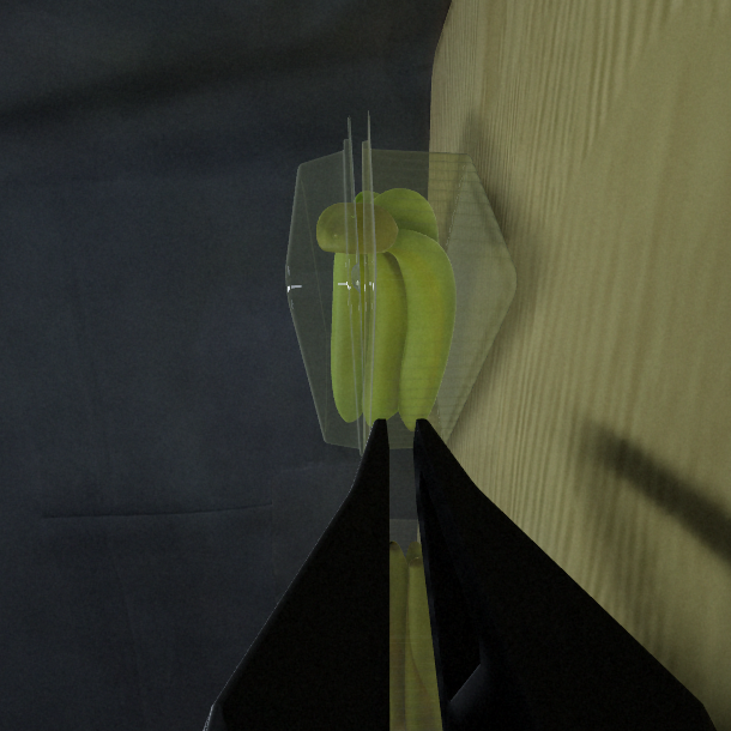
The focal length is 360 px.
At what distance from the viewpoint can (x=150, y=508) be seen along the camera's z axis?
0.462 m

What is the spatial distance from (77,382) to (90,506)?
0.165 meters

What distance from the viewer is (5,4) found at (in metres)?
0.241

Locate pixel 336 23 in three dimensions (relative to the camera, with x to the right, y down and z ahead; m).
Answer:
(-0.022, -0.251, 0.266)

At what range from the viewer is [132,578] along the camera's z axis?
1.604 ft

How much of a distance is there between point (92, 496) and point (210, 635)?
0.255 metres

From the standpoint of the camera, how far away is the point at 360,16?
0.261 meters

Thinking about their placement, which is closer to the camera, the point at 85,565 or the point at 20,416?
the point at 20,416

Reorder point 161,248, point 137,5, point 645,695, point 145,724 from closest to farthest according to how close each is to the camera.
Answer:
1. point 645,695
2. point 137,5
3. point 161,248
4. point 145,724

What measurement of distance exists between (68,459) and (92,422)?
0.207 feet

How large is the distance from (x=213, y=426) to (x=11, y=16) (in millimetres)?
377

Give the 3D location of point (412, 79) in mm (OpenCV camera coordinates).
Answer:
(44, -264, 335)

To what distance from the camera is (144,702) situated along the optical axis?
521 millimetres

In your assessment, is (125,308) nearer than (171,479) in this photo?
Yes

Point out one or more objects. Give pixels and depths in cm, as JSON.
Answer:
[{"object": "clear plastic clamshell container", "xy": [429, 219], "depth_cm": 16.8}]

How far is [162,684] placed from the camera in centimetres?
51.7

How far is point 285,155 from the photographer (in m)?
0.363

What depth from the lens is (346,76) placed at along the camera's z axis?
0.321 meters
